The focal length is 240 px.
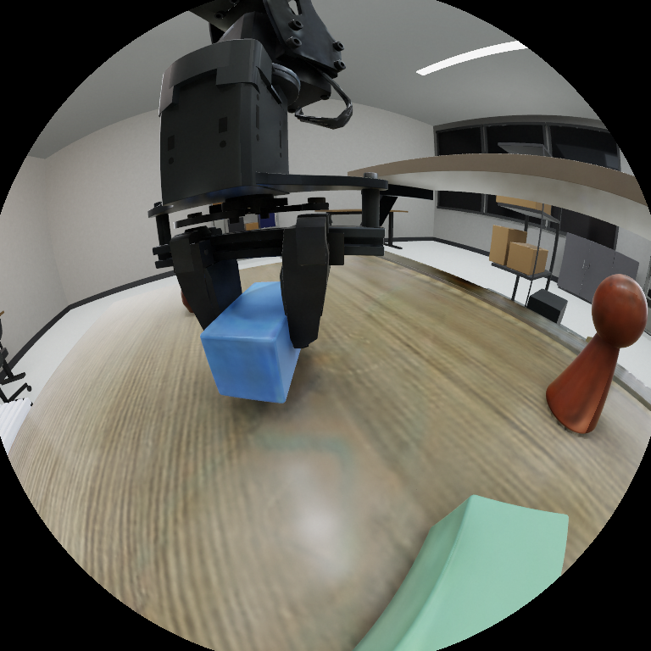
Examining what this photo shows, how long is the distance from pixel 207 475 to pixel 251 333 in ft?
0.183

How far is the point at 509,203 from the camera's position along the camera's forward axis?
96.5 centimetres

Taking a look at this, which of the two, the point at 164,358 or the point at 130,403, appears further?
the point at 164,358

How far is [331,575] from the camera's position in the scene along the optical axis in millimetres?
38

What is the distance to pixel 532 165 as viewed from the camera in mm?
91

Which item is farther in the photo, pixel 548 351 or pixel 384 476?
pixel 548 351

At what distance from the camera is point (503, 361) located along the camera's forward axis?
11.3 cm

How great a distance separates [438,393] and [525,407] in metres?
0.049

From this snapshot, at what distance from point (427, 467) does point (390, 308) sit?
0.132 metres

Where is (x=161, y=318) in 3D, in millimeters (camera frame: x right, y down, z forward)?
(-155, -7, 187)

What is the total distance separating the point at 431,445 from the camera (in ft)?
0.249

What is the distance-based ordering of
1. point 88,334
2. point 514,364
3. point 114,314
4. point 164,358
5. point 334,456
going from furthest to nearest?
point 114,314 > point 88,334 > point 164,358 > point 514,364 > point 334,456

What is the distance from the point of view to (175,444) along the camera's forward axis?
3.02 inches

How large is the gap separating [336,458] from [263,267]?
11.28 inches

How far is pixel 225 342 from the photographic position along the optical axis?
7.4cm

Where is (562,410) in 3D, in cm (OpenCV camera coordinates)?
(11.2, 4.0, 6.6)

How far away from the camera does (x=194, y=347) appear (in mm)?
142
